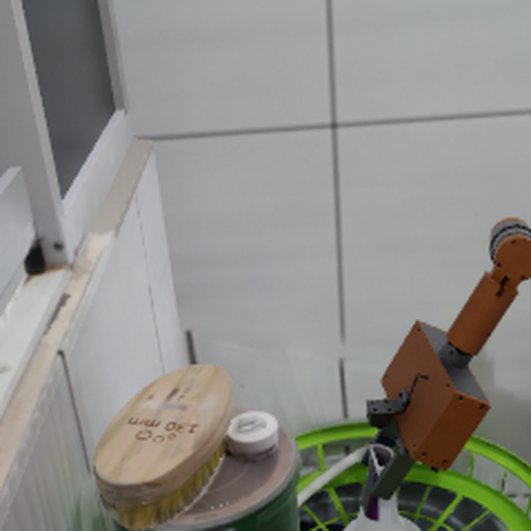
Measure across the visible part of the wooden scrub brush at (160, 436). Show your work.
Real span ≈ 7.3 cm
Endpoints: (122, 406), (210, 477)
Apparent span = sqrt((210 - 122)^2 + (477 - 406)^2) = 113 px
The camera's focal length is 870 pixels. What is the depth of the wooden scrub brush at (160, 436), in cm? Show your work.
Depth = focal length * real span / apparent span = 870 * 7.3 / 113 = 56.2 cm
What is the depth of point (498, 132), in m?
1.043
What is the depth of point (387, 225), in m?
1.093
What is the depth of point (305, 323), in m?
1.154
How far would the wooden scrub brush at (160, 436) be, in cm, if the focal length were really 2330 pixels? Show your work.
Depth = focal length * real span / apparent span = 2330 * 7.3 / 113 = 150.5 cm
